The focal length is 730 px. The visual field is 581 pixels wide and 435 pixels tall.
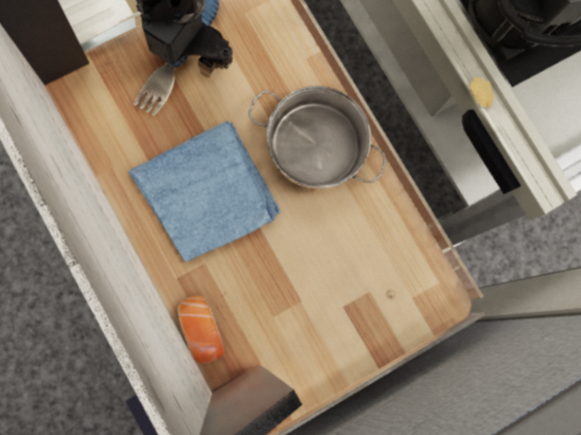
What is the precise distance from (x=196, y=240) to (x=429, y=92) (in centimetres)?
50.3

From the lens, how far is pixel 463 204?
4.142 feet

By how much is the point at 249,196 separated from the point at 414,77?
46.7 cm

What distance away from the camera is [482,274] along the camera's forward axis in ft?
4.084

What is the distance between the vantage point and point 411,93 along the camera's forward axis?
108.4cm

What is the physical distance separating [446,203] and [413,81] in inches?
10.76

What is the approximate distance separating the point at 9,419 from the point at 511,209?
2.710 ft

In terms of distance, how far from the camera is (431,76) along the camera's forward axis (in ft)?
3.303

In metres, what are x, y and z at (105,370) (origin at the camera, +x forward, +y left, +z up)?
(1.166, 0.297, -0.246)

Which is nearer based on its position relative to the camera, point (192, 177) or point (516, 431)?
point (516, 431)

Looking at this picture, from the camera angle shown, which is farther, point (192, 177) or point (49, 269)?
point (49, 269)

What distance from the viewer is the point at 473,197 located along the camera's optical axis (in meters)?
1.066

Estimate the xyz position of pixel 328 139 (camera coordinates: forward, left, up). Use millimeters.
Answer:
(707, -37, 76)

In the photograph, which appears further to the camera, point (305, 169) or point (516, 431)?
point (305, 169)

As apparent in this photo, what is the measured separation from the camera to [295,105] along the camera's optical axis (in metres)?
0.708

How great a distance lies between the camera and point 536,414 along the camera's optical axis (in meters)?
0.414

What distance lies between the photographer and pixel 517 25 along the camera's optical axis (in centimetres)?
63.9
